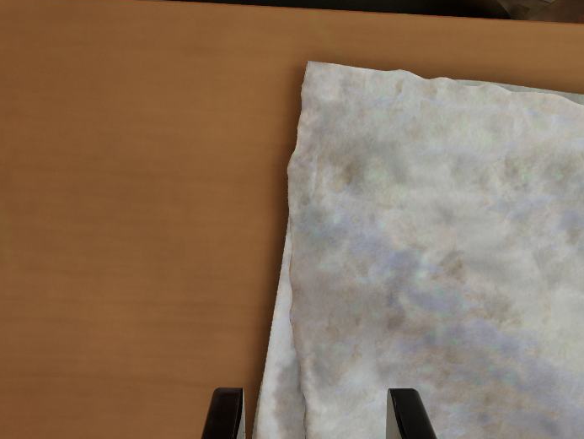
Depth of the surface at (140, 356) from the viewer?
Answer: I'd say 209 mm.
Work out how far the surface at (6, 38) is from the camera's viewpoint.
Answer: Approximately 185 mm.
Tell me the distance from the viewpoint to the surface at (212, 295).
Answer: Estimated at 204 mm.
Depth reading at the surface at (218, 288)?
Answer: That's 203 mm.
